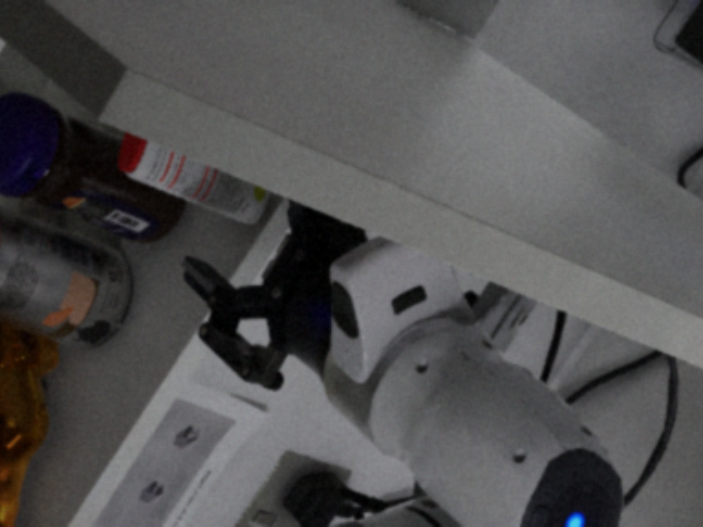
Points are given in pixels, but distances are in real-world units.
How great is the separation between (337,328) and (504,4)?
709mm

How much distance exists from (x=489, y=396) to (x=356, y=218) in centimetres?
54.5

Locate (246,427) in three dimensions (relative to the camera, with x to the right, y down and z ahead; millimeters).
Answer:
(-86, 134, 2272)

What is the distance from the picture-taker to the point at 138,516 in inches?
89.24

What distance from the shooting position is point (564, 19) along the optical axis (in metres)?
2.229

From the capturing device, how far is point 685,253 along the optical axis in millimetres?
1270

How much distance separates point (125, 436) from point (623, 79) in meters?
0.667

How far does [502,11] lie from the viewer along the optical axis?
218.6cm

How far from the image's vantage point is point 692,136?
2396 millimetres

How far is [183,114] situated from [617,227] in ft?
1.245

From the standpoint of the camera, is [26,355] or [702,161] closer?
[26,355]

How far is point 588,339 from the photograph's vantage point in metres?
2.461

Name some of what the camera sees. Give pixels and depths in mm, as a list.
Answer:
- silver cylindrical container (63, 282): 1804 mm

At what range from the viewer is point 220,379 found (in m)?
2.234

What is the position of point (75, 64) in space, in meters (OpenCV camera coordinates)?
(-0.086, -0.062, 0.866)

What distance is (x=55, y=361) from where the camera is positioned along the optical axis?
1876 millimetres

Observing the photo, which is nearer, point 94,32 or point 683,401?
point 94,32

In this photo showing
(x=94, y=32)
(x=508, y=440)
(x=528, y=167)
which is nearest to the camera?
(x=94, y=32)
